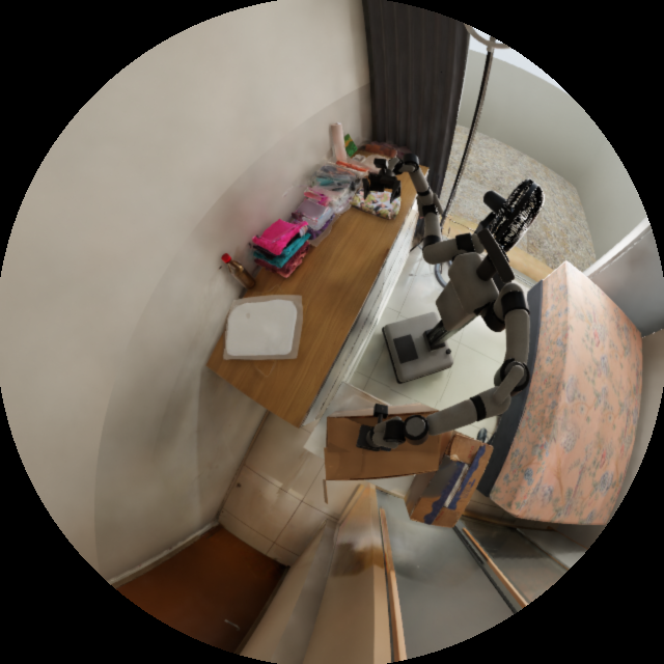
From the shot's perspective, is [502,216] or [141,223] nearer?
[141,223]

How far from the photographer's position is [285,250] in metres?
0.887

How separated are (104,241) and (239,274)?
1.751 ft

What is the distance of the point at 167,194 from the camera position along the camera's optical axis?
1.448ft

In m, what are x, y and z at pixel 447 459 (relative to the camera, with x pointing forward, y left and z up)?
(0.725, -0.447, -0.491)

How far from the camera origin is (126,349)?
50.8cm

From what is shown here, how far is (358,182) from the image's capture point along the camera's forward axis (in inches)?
39.50

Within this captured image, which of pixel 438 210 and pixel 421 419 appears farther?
pixel 438 210

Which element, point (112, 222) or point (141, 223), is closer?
point (112, 222)

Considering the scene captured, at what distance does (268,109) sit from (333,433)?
1176mm

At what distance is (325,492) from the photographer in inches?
26.54

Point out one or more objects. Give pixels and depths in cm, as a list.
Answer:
- brown carton (434, 485): 70.6 cm
- standing fan (491, 200): 105.3 cm

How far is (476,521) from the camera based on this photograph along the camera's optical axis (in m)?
1.211

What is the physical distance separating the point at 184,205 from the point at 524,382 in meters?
1.028

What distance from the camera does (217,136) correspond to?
1.511 ft

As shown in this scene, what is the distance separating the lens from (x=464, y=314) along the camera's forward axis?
0.799m

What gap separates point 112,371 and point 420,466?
1.039 m

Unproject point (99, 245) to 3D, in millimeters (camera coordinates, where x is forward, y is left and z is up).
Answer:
(324, 558, 207)
